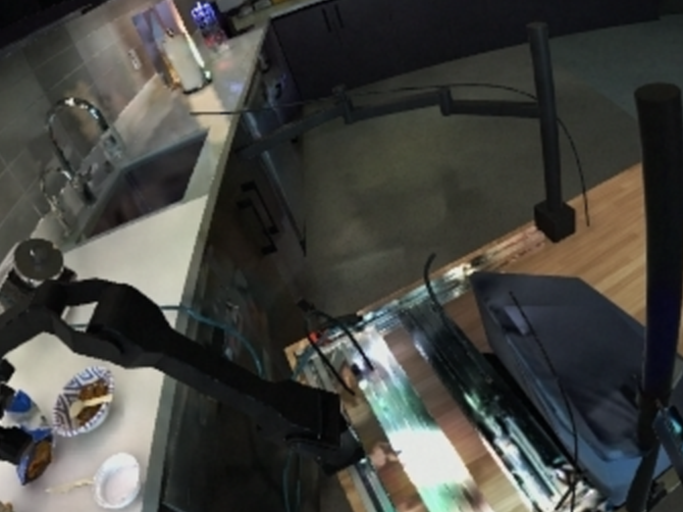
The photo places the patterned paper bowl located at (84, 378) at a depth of 31.2 inches.
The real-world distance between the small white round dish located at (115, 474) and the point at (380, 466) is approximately 16.4 inches.
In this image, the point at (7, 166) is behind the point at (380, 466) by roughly 21.7 inches.
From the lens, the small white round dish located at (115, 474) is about 25.1 inches away.
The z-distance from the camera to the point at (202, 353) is 20.6 inches.
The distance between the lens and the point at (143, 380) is 30.8 inches.
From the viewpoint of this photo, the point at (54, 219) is 54.6 inches away.
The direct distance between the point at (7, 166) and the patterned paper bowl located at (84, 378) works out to 34.0 inches.
